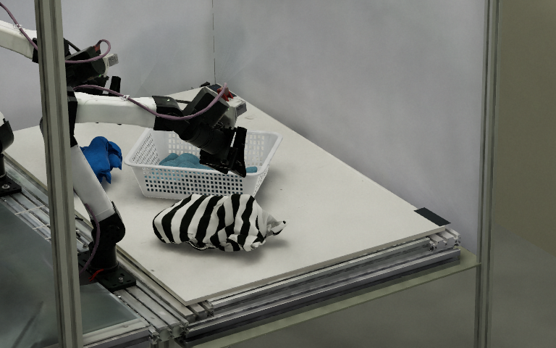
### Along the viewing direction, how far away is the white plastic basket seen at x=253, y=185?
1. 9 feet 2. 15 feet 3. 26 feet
2.

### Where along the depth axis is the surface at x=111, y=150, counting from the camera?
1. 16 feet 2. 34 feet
1.

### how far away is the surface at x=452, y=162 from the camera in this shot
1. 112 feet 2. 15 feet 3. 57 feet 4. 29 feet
2.

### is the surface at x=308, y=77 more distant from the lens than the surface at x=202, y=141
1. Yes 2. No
1.

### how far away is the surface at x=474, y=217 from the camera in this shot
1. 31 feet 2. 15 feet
2.

